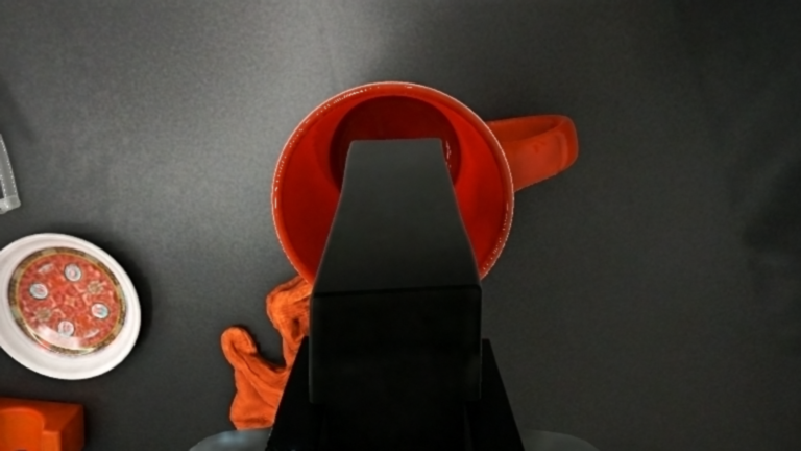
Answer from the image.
How far is the small dish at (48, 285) from my fingertips? Tell me briefly.

Something like 314mm.

